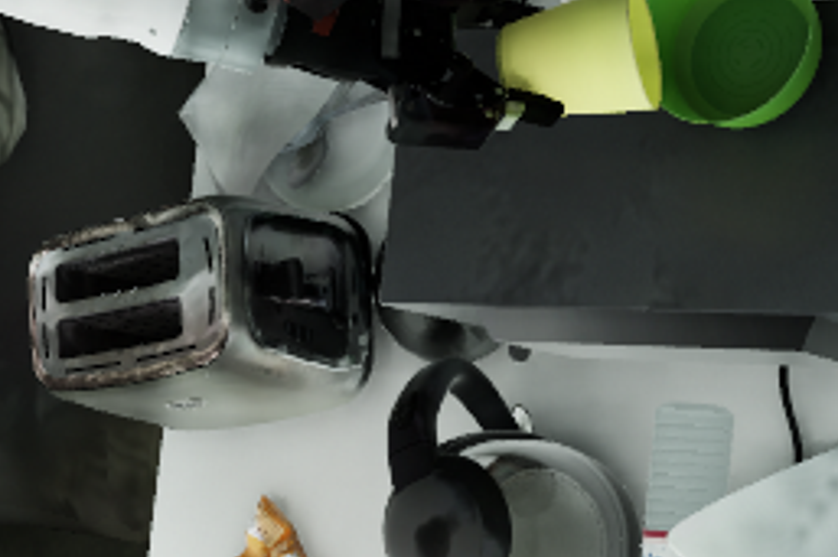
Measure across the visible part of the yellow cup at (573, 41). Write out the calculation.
Physical size ≈ 6.4 cm
Opposite edges: (566, 3), (588, 113)
Apparent size = √((588 - 566)² + (113 - 3)²) = 112 px
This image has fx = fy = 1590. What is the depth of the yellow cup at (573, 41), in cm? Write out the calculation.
Depth = focal length · physical size / apparent size = 1590 · 6.4 / 112 = 90.9 cm
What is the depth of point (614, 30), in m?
0.898
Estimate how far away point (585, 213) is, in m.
1.074
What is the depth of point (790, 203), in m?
1.004
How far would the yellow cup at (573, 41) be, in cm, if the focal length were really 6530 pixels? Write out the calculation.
Depth = focal length · physical size / apparent size = 6530 · 6.4 / 112 = 373.1 cm
